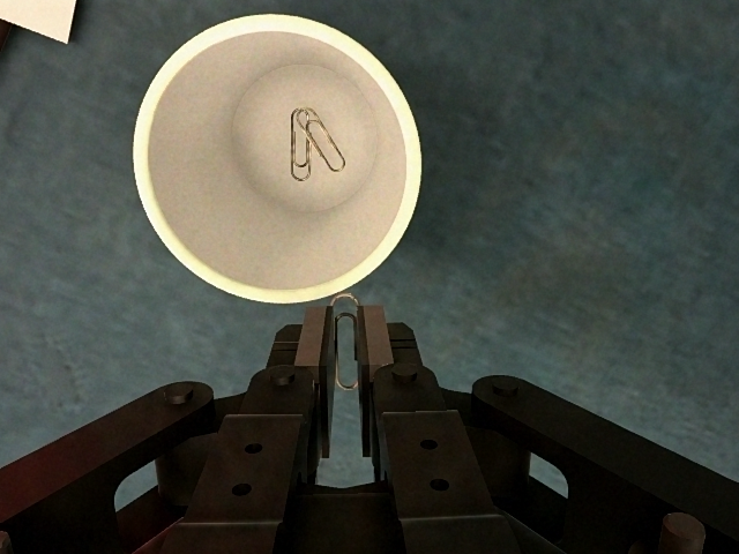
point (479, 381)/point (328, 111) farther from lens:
Point (328, 111).
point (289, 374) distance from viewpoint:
11.6 centimeters.
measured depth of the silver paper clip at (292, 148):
24.0 centimeters.
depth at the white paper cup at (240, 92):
22.8 centimeters.
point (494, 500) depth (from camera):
11.3 centimeters.
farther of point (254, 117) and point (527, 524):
Point (254, 117).
